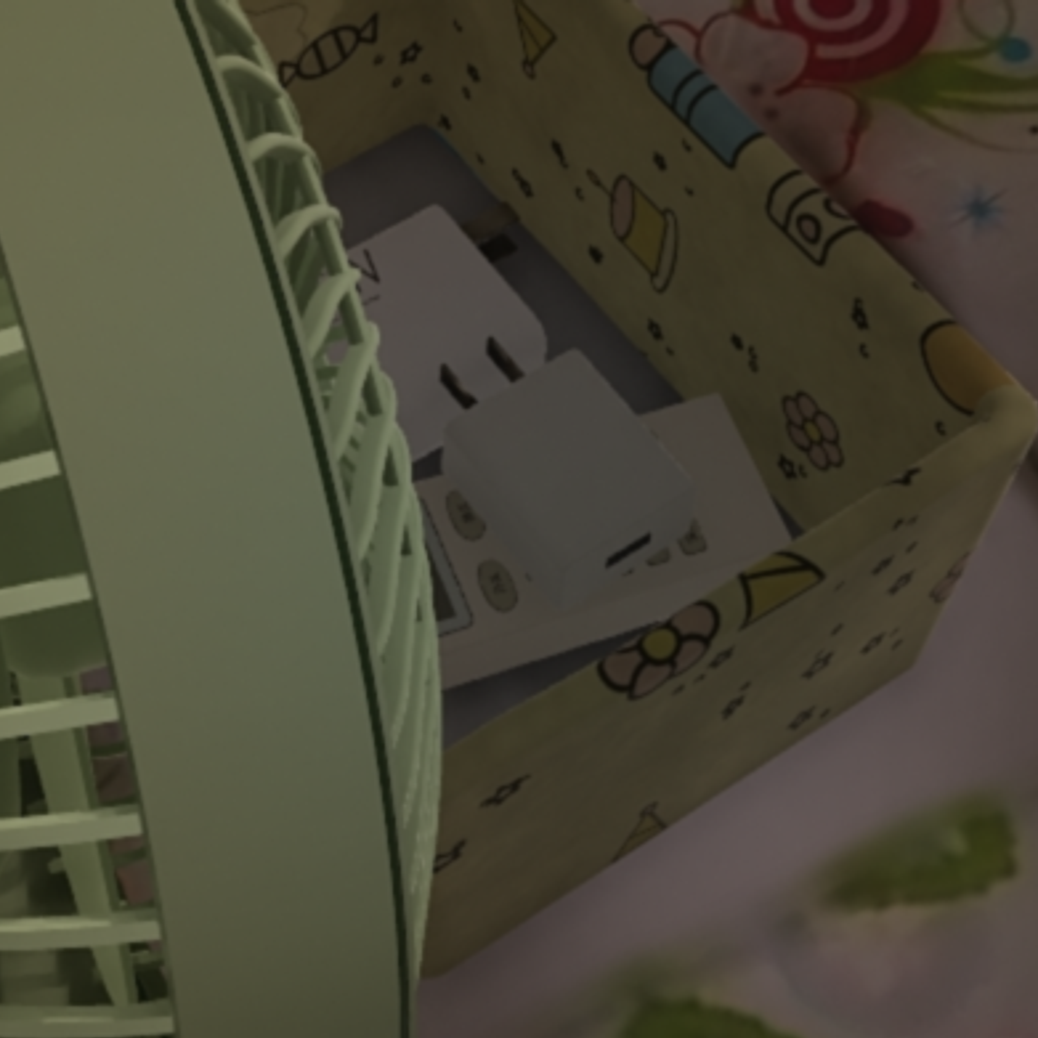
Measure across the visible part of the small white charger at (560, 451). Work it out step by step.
Real size ~ 4.1 cm
Opposite edges: (480, 517), (622, 401)
Size in pixels = sqrt((622 - 480)**2 + (517 - 401)**2) = 183 px
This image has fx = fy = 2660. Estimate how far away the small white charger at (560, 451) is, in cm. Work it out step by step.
Depth = focal length * real size / size in pixels = 2660 * 4.1 / 183 = 59.6 cm
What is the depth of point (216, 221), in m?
0.27
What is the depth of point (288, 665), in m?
0.27
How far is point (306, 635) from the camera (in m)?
0.27
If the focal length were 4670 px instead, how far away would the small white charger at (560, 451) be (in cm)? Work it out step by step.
Depth = focal length * real size / size in pixels = 4670 * 4.1 / 183 = 104.6 cm
